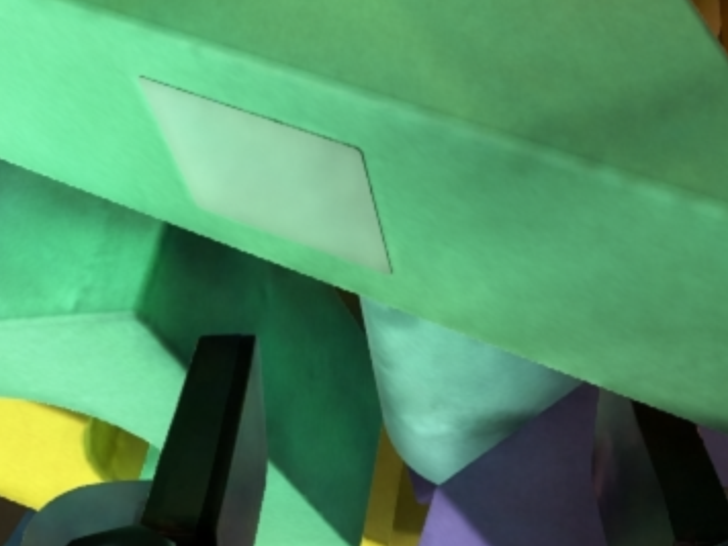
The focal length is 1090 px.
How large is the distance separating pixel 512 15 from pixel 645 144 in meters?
0.018

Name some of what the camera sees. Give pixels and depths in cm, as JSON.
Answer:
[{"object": "green foam triangular block", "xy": [438, 131], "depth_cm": 8.9}]

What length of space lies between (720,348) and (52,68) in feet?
0.235

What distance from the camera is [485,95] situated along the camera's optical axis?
89 millimetres

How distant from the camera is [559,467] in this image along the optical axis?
155mm

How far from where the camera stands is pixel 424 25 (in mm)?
94

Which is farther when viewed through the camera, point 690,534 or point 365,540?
point 365,540

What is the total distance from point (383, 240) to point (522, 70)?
0.085 feet

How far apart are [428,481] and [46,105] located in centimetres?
10.2

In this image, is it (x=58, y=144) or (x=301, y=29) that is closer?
(x=301, y=29)

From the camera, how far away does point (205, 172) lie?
0.380 feet

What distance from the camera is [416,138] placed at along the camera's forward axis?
0.301 feet

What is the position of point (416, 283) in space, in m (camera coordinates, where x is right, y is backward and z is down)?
(0.005, -0.114, 0.001)

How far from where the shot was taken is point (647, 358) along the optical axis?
0.339ft

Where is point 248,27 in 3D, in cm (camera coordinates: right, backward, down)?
(-1.0, -9.7, -2.2)

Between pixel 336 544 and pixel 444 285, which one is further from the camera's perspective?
pixel 336 544

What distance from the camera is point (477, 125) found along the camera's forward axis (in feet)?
0.288

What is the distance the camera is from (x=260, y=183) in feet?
0.366
